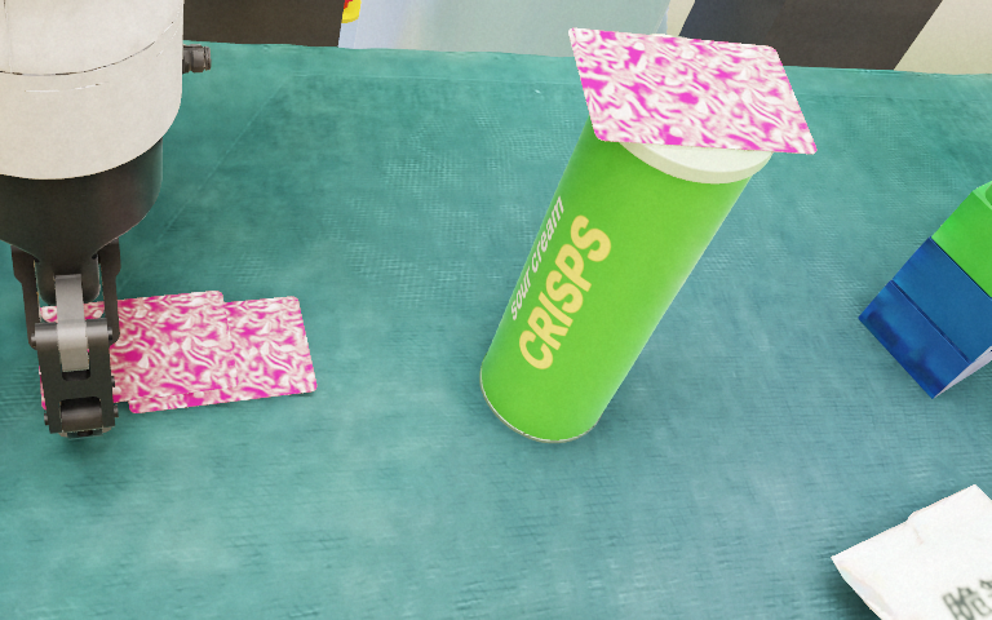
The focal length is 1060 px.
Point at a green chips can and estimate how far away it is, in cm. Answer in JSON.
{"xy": [570, 283], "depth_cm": 44.1}
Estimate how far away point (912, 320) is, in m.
0.60
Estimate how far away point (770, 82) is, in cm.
40.5
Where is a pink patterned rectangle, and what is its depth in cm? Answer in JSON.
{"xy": [651, 67], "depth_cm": 39.3}
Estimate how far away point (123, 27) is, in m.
0.31
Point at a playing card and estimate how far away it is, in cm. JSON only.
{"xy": [261, 335], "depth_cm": 52.7}
